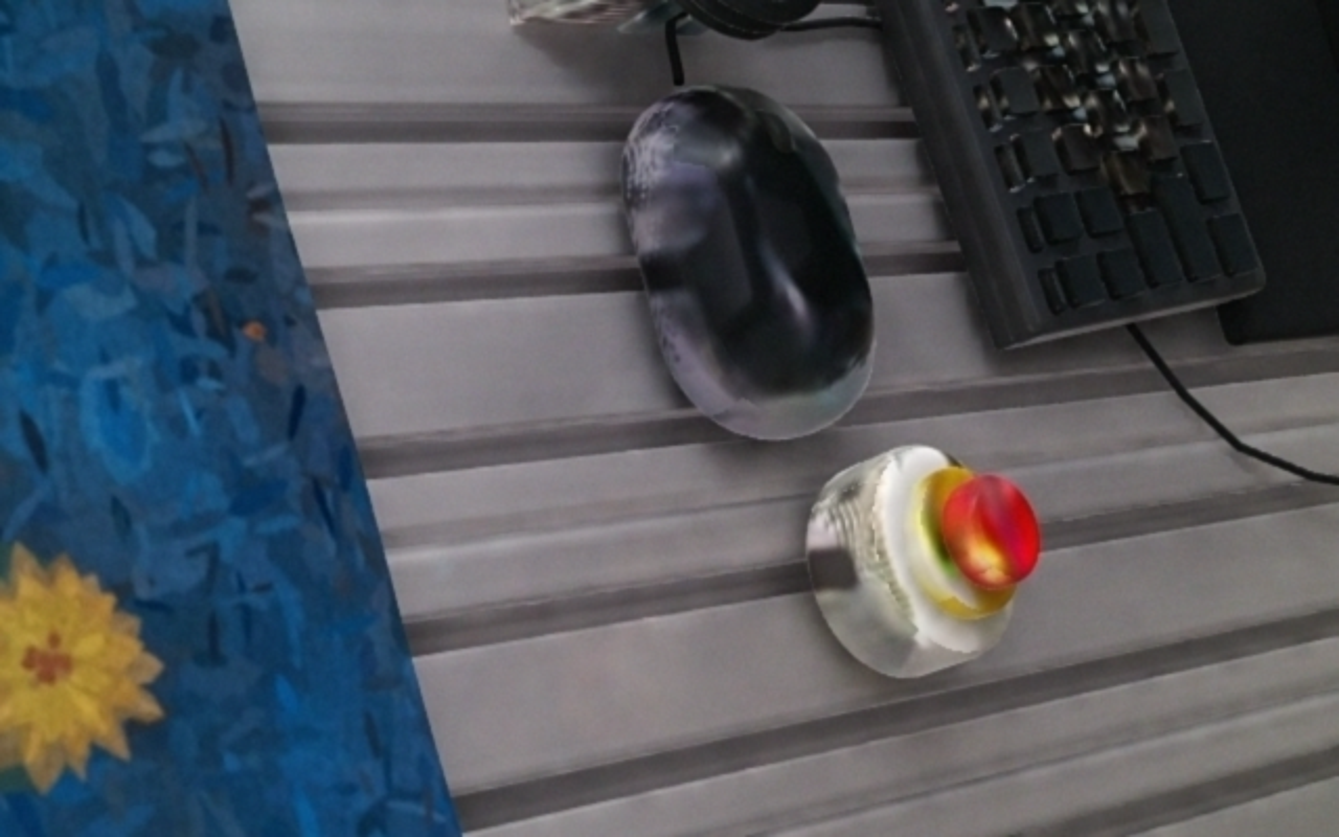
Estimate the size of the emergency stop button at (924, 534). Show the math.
True size ≈ 5.5 cm
Edges: (864, 663), (959, 460)
Size in the image = √((959 − 864)² + (663 − 460)²) = 224 px
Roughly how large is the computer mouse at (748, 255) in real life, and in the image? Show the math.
True size ≈ 9.0 cm
Edges: (702, 86), (798, 437)
Size in the image = √((798 − 702)² + (437 − 86)²) = 364 px
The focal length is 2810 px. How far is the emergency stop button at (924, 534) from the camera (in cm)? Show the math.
Distance = focal length × true size ÷ size in the image = 2810 × 5.5 ÷ 224 = 69.0 cm
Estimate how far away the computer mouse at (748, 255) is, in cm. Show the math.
Distance = focal length × true size ÷ size in the image = 2810 × 9.0 ÷ 364 = 69.5 cm
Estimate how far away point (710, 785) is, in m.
0.660
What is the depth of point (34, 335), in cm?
57.4
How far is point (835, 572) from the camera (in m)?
0.691
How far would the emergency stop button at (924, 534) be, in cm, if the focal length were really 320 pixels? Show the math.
Distance = focal length × true size ÷ size in the image = 320 × 5.5 ÷ 224 = 7.9 cm
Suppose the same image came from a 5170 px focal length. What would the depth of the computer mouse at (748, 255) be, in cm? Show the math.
Distance = focal length × true size ÷ size in the image = 5170 × 9.0 ÷ 364 = 127.8 cm
